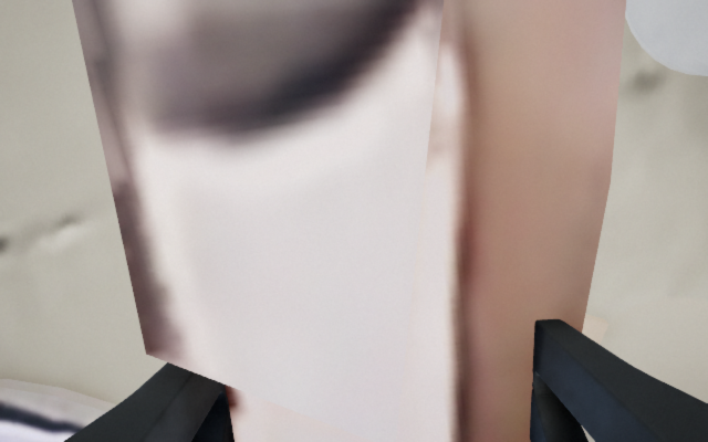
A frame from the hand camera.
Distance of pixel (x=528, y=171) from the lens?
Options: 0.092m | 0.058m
0.092m
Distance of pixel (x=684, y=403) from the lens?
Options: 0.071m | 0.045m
0.071m
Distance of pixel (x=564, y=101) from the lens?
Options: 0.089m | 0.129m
0.089m
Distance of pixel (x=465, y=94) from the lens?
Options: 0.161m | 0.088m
0.088m
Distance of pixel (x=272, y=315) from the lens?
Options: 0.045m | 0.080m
0.080m
